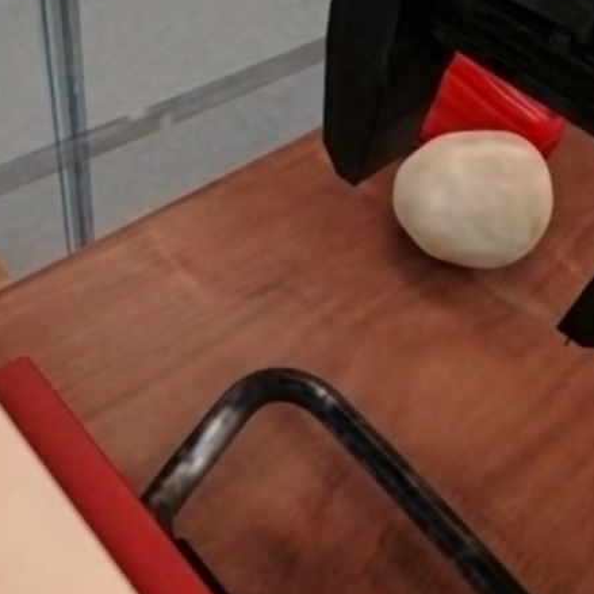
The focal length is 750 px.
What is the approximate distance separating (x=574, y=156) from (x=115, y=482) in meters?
0.268

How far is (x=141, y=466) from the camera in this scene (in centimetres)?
20.0

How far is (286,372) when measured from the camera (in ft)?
0.585

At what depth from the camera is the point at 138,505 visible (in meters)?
0.106

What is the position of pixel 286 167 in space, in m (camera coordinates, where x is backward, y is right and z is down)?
(-0.283, -0.004, -0.049)

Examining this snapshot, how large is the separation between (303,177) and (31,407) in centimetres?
18.5

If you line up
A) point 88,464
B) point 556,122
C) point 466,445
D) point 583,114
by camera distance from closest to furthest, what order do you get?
point 88,464 < point 583,114 < point 466,445 < point 556,122

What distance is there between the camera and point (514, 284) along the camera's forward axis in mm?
266

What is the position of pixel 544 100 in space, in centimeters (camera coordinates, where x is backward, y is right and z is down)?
(-13.4, 4.4, -3.5)

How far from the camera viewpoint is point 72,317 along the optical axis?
0.226 m

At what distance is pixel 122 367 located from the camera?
21.8cm

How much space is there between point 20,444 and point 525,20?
0.349 ft

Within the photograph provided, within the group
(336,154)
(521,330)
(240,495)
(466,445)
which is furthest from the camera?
(521,330)

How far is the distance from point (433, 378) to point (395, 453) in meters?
0.067

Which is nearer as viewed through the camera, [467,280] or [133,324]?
[133,324]

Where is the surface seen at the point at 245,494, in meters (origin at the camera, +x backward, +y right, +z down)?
(-0.200, -0.014, 0.053)

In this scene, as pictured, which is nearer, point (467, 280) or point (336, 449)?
point (336, 449)

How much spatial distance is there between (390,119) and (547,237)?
0.489 ft

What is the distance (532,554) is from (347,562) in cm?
5.3

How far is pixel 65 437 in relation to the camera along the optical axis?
0.362ft

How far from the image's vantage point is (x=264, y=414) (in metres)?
0.216

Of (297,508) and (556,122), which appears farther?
(556,122)

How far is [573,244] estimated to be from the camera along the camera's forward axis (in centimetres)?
28.4
